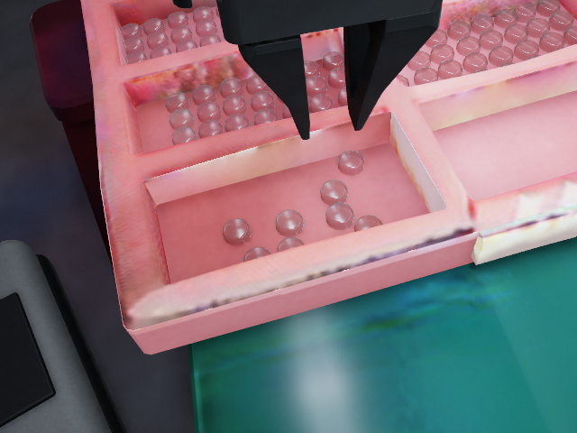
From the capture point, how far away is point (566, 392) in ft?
0.784

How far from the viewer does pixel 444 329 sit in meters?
0.259

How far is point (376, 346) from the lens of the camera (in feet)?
0.842

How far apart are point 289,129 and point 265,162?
0.073ft

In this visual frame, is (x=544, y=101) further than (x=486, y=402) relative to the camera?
Yes

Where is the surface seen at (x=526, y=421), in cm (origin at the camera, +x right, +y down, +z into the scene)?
(9.8, 8.4, 23.4)

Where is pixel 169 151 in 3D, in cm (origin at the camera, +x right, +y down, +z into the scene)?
(-6.2, -3.4, 29.6)

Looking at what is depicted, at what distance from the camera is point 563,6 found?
14.62 inches

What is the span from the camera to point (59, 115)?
0.873 meters

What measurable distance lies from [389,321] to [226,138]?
123 mm

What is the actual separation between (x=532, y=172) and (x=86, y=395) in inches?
29.52

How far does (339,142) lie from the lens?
30.6 centimetres

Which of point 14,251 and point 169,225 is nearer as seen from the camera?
point 169,225

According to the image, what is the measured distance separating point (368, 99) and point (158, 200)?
0.428ft

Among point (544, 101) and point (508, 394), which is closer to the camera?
point (508, 394)

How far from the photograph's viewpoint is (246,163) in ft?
0.980

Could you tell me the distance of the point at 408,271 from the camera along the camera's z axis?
0.266 m
